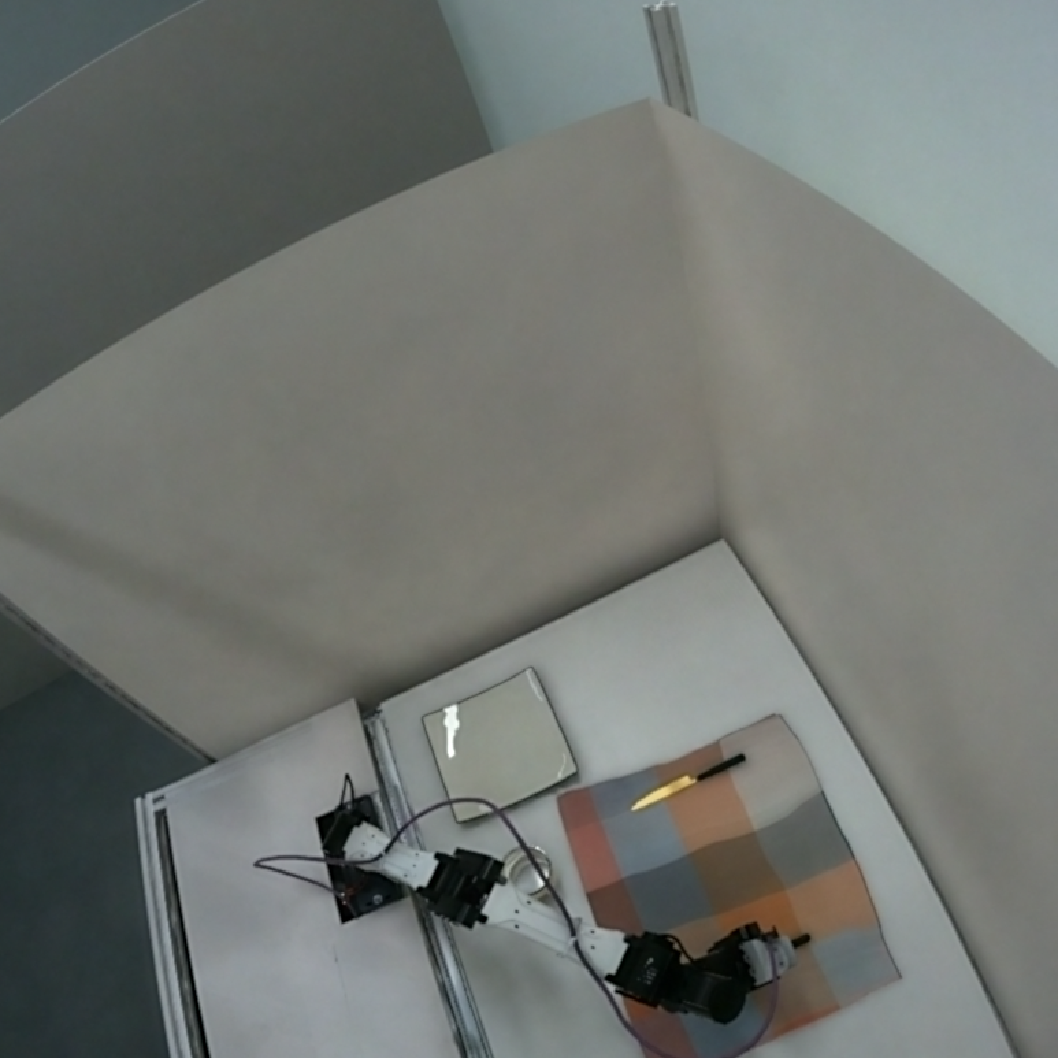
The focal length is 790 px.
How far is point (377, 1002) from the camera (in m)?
1.146
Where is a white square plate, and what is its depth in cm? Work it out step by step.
Pixel: (505, 761)
Endpoints: (439, 773), (556, 719)
Apparent size = √((556 - 439)² + (773 - 719)²) = 129 px
Physical size ≈ 21.7 cm
Depth = focal length × physical size / apparent size = 790 × 21.7 / 129 = 132.9 cm
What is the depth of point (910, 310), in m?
0.524
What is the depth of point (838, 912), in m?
0.985
